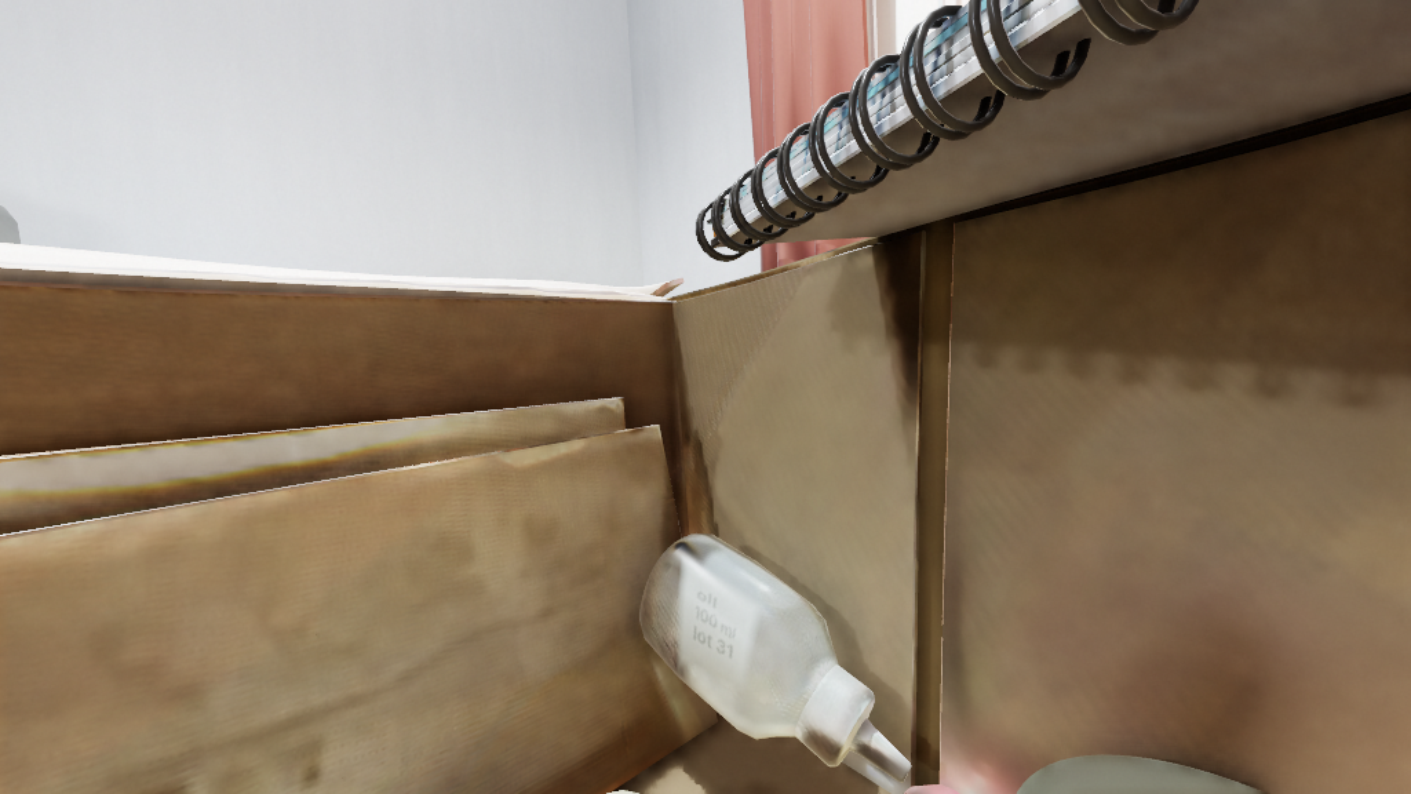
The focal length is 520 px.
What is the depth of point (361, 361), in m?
0.190
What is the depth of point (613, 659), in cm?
23.9
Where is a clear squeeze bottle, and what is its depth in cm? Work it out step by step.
Pixel: (759, 662)
Edge pixels: (651, 571), (811, 695)
Span in the image = √((811 - 651)² + (695 - 571)²) = 202 px
True span ≈ 8.0 cm
Distance = focal length × true span / span in the image = 520 × 8.0 / 202 = 20.6 cm
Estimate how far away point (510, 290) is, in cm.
24.0
